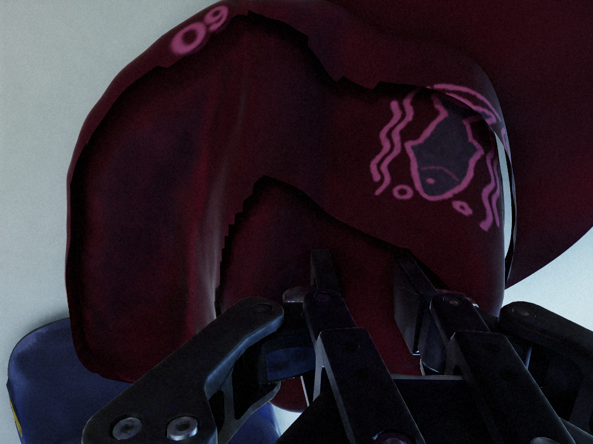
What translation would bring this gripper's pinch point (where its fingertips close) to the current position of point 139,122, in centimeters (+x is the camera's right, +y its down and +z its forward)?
(-9.0, -6.2, 0.5)

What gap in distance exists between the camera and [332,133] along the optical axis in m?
0.18

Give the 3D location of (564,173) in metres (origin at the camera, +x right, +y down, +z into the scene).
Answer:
(0.127, -0.023, 0.203)

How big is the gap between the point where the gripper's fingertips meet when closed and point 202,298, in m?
0.08

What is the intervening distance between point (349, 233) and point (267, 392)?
73mm

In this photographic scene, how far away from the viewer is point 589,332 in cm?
11.2

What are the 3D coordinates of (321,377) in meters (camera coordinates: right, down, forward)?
(0.006, 0.036, 0.101)

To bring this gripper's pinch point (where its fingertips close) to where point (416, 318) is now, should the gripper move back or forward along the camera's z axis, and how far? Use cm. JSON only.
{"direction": "back", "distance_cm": 3.4}

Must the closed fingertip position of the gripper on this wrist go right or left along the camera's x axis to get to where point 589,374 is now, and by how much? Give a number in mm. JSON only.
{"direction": "right", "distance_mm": 45}

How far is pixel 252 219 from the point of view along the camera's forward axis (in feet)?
0.55

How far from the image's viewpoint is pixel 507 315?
4.69 inches

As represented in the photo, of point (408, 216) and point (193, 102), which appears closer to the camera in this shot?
point (408, 216)

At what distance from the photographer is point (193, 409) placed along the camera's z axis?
0.08m

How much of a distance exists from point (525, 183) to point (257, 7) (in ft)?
0.47

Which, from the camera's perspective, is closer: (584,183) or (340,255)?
(340,255)

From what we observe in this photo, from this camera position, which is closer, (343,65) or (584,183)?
(343,65)

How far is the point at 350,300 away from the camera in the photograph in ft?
0.55

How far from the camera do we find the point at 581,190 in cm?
20.6

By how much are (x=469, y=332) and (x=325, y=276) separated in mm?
54

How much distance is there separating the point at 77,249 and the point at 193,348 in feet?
0.42

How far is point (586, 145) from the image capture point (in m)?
0.20

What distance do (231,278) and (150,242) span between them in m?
0.06

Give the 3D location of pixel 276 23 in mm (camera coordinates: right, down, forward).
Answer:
(-8, -78, 169)

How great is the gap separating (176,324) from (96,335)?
3.6cm

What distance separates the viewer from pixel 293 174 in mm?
162

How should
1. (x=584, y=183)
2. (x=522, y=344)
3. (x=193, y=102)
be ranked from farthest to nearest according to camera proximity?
(x=584, y=183) → (x=193, y=102) → (x=522, y=344)

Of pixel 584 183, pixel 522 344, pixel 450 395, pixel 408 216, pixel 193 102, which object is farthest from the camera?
pixel 584 183
